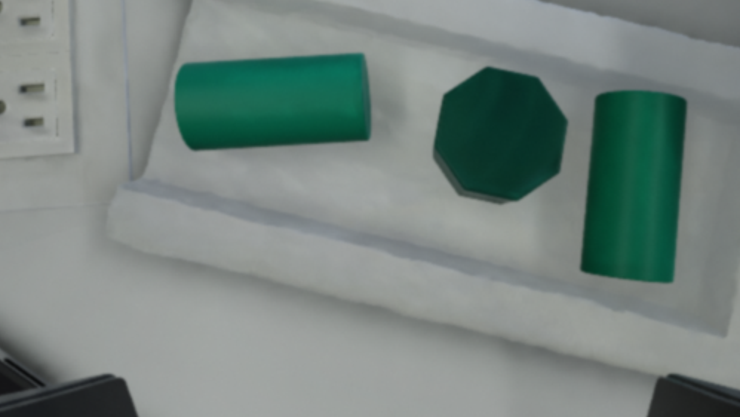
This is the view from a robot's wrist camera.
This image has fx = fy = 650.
[INFO] range to the green block at (501, 159): 18.5 cm
[INFO] range to the spot at (189, 275): 24.7 cm
[INFO] the spot at (674, 135) depth: 19.4 cm
[INFO] the green cylinder at (300, 115) observed depth: 20.4 cm
